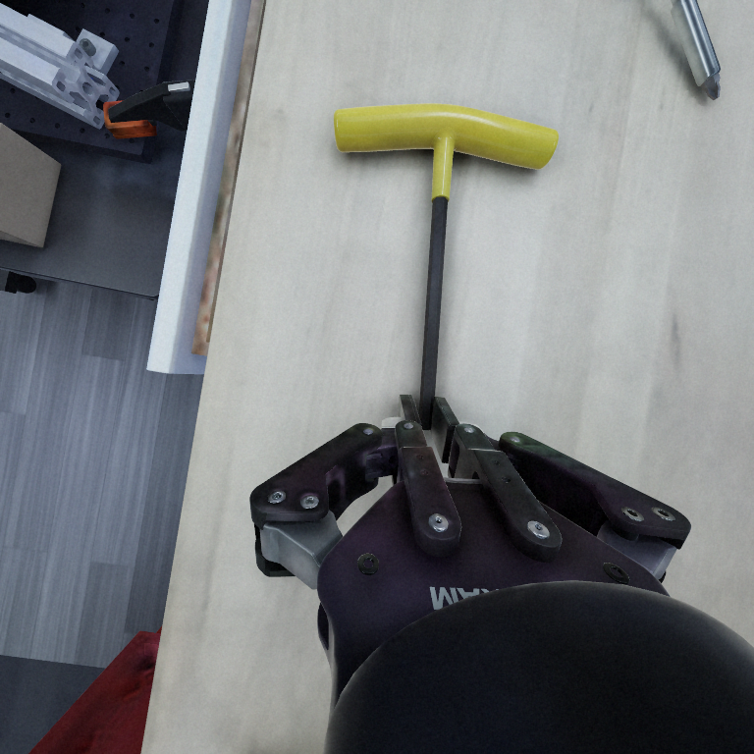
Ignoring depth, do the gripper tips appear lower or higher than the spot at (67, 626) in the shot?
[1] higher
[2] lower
1

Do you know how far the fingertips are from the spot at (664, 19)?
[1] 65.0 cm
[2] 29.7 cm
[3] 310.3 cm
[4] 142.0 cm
2

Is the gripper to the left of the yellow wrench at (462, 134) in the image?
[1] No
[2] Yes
2

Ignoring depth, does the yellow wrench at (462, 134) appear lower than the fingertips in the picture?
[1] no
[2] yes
1

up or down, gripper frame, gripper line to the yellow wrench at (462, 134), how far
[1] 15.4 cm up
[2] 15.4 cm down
1

